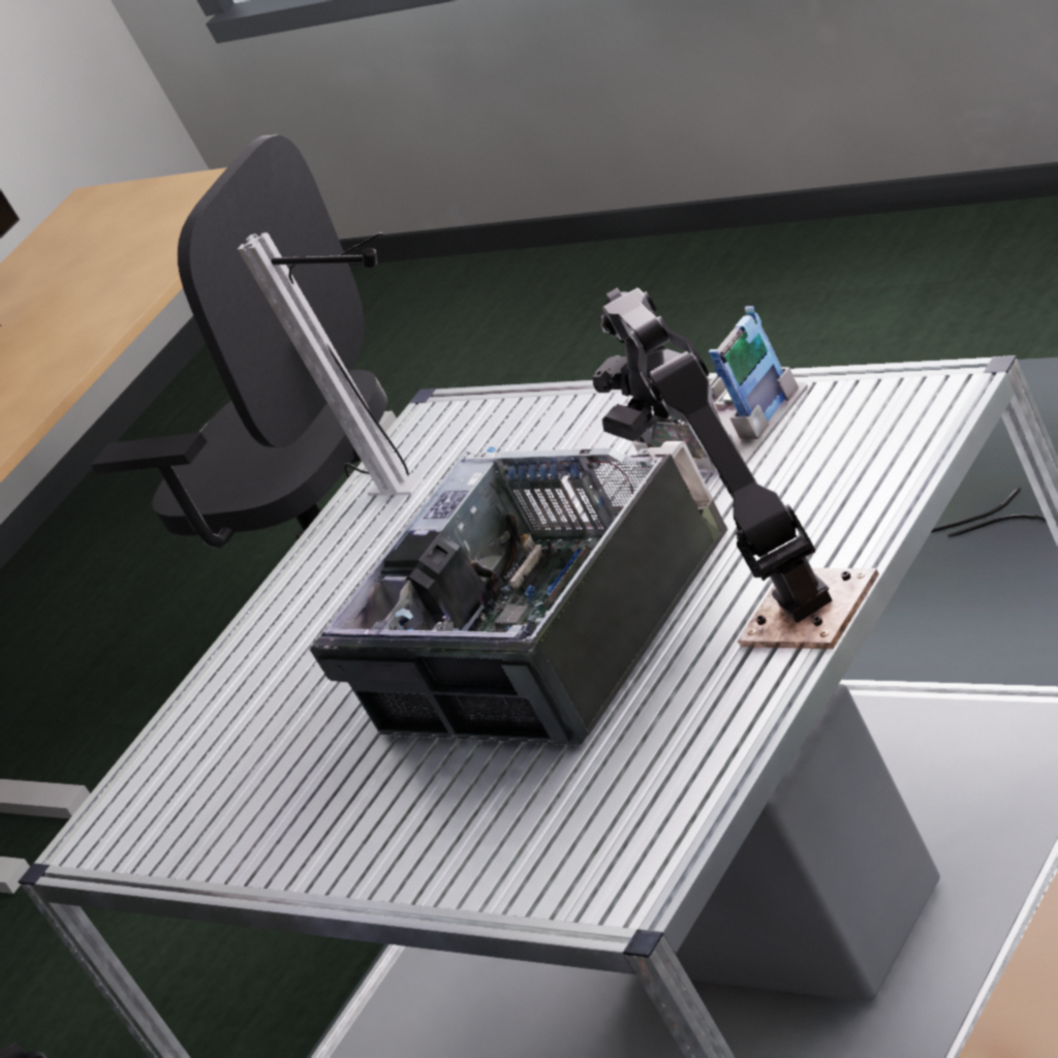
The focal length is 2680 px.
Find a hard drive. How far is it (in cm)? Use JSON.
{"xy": [745, 371], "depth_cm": 410.1}
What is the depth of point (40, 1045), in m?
5.176
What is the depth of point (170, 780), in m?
4.098
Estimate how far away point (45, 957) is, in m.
5.407
